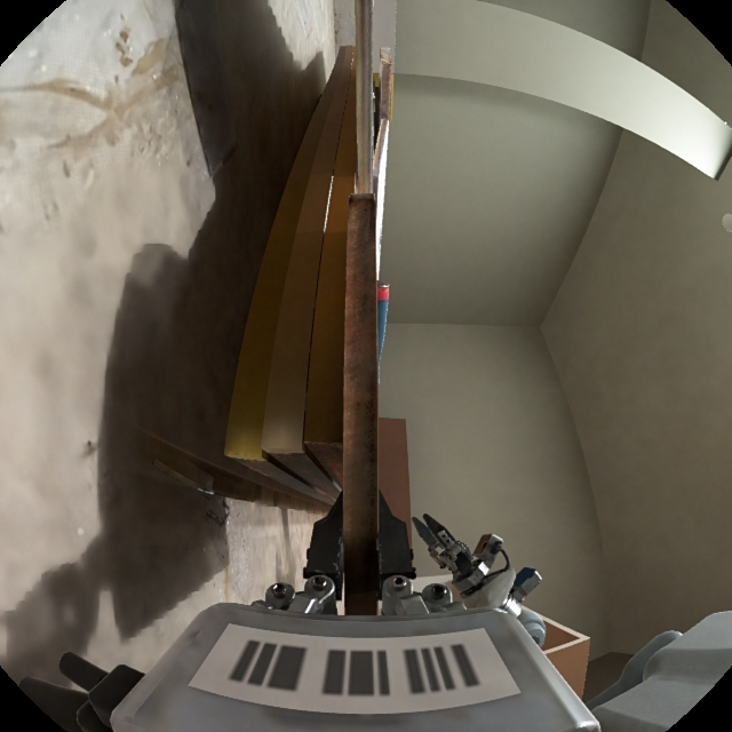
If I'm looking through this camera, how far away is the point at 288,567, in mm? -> 510 millimetres or so.
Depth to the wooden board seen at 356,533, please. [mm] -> Estimated at 117 millimetres.
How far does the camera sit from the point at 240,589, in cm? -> 29.1 centimetres from the camera.
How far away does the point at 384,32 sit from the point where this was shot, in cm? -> Its depth is about 98.8 centimetres.
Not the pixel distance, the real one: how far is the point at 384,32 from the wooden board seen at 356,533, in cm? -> Around 190.1 centimetres, point to point.
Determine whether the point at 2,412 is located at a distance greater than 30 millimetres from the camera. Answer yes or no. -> Yes.
